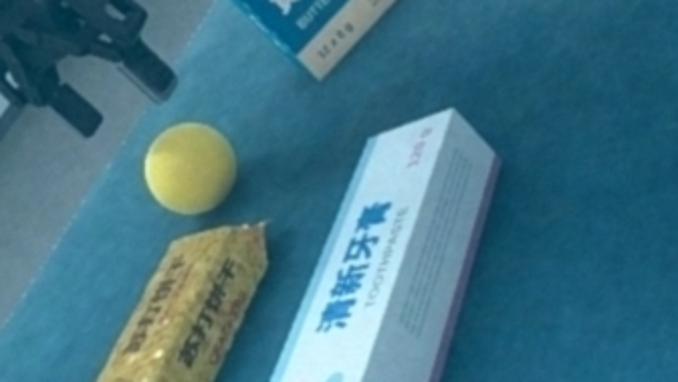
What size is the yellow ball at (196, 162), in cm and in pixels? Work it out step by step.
Physical size ≈ 5.9 cm
Endpoints: (159, 200), (221, 137)
Size in pixels = √((221 - 159)² + (200 - 137)²) = 88 px
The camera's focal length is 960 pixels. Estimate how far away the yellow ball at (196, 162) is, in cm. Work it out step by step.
Distance from the camera = focal length · physical size / size in pixels = 960 · 5.9 / 88 = 64.4 cm
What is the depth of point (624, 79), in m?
0.442
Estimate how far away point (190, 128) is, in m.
0.647
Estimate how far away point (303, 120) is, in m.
0.662
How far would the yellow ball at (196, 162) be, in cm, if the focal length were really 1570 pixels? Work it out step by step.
Distance from the camera = focal length · physical size / size in pixels = 1570 · 5.9 / 88 = 105.3 cm
